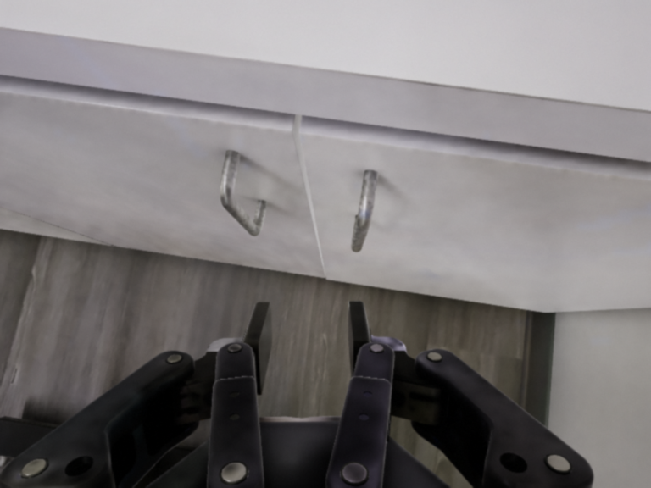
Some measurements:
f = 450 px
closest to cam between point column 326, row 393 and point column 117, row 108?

point column 117, row 108

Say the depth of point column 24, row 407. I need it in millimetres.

979

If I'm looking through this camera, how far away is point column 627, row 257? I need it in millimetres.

342

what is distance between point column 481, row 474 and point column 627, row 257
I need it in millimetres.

293

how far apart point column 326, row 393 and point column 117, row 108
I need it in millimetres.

858

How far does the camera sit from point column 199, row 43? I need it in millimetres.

157

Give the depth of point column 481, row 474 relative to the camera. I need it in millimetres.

124

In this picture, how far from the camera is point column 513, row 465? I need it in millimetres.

106

